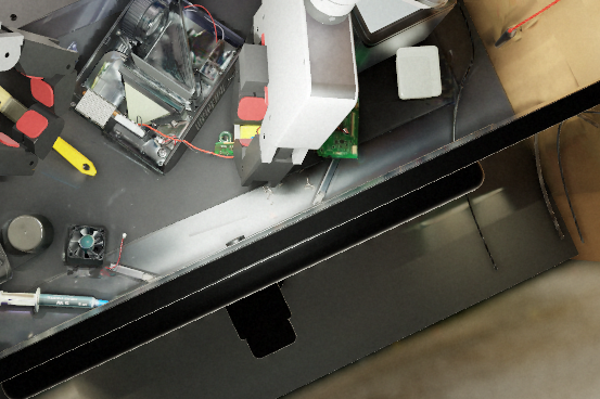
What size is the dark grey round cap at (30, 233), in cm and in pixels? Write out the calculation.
Real size ≈ 6.0 cm
Opposite edges: (7, 233), (54, 233)
Size in the image = 54 - 7 = 47 px
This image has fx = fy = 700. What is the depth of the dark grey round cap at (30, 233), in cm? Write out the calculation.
Depth = focal length * real size / size in the image = 700 * 6.0 / 47 = 89.4 cm
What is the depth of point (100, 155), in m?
0.962
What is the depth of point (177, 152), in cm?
91.1
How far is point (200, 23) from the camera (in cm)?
95.4
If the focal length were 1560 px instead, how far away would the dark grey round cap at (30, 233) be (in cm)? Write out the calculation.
Depth = focal length * real size / size in the image = 1560 * 6.0 / 47 = 199.1 cm
